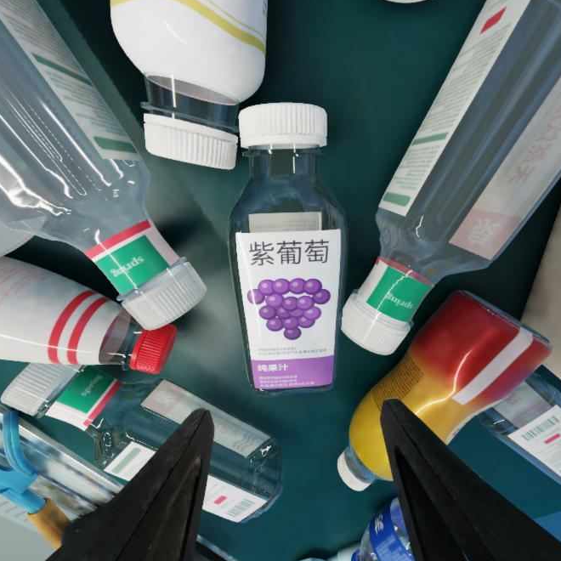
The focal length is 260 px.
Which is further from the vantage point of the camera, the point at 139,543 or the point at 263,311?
the point at 263,311

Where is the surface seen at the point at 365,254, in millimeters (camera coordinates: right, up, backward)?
(59, 17, -177)

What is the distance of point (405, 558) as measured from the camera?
9.39 inches

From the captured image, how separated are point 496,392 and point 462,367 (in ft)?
0.078

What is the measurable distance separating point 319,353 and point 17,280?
6.43 inches

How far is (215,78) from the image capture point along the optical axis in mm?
104

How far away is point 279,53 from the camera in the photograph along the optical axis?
0.138m

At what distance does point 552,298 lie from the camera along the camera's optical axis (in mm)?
167

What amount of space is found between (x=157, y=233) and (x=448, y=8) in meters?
0.183

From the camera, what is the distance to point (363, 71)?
0.140 meters

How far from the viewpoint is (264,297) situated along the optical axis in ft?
0.404

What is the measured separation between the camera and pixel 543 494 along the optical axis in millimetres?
295

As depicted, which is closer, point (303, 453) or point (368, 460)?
point (368, 460)

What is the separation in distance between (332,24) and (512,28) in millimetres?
77

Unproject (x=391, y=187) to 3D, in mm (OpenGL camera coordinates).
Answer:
(63, 51, -146)

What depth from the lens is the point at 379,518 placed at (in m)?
0.276

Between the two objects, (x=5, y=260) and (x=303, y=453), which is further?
(x=303, y=453)
